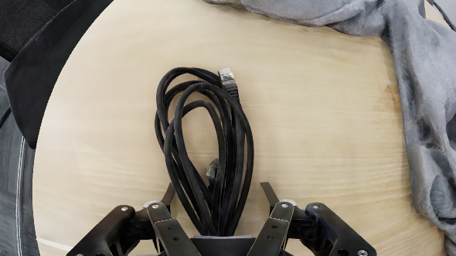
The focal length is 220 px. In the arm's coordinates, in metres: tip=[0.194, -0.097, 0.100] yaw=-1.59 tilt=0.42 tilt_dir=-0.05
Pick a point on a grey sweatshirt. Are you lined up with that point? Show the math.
Grey sweatshirt: pixel (421, 39)
Going straight down, the gripper lands at: (219, 191)
Offset right in the image ~ 0.250 m
Offset up in the image ~ 0.149 m
Image right, in the arm's axes = (cos(yaw), sin(yaw)) = (cos(-1.59), sin(-1.59)) = (-0.019, -1.000)
Image up, in the arm's axes = (-sin(yaw), cos(yaw)) = (1.000, -0.019)
Move = offset right * image right + offset up * image up = 0.250 * (-0.019, -1.000) + 0.149 * (1.000, -0.019) = (0.144, -0.253) m
Goal = tip + move = (0.194, -0.097) + (0.144, -0.253) = (0.338, -0.350) m
Length of the move = sqrt(0.144**2 + (-0.253)**2) = 0.291 m
Lined up (within 0.02 m)? 0.291 >= 0.02, so no
